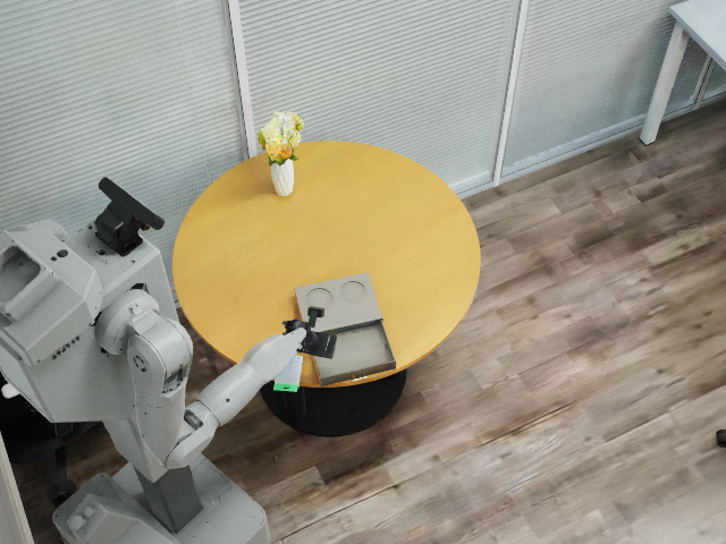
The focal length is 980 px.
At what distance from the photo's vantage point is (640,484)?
352.1 centimetres

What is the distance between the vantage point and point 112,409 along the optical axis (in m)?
2.396

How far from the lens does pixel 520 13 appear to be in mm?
3611

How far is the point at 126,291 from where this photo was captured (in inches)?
85.73

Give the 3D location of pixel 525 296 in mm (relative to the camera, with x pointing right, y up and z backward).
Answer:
(670, -100, -4023)

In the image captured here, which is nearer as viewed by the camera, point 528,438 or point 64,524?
point 64,524

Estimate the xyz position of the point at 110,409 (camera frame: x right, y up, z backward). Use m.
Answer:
(-0.612, -0.334, -2.388)

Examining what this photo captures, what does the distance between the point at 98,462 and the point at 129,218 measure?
67.82 inches

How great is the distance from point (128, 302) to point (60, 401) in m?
0.284

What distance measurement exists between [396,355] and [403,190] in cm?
66.9

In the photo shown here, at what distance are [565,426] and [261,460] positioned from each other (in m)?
1.137

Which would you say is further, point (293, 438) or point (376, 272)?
point (293, 438)

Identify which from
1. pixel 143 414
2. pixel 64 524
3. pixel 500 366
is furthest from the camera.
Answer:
pixel 500 366

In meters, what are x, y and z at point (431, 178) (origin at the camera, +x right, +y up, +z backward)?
(0.240, 0.327, -3.418)

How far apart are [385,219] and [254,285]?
0.503 metres

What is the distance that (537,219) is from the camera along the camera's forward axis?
427.1 cm

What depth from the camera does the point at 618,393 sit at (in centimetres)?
374.6

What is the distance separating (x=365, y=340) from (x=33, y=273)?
3.981 feet

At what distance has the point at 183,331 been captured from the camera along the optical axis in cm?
215.1

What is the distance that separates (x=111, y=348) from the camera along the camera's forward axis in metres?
2.174

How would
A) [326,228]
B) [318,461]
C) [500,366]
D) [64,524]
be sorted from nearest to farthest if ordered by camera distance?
[64,524] < [326,228] < [318,461] < [500,366]

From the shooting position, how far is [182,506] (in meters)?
3.079

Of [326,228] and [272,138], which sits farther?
[326,228]
